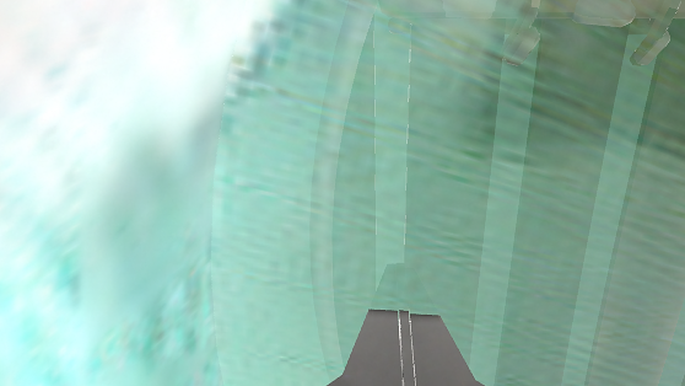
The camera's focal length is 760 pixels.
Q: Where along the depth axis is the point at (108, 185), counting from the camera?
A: Depth: 0.071 meters.
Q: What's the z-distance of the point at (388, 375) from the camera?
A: 0.080 meters or so.
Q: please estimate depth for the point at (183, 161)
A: Close to 0.080 meters.
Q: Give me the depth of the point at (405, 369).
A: The depth is 0.081 meters.
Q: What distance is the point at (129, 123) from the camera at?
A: Looks like 0.069 meters.
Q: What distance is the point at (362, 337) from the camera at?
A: It's 0.088 meters away.
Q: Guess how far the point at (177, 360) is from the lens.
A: 0.093 meters or so.
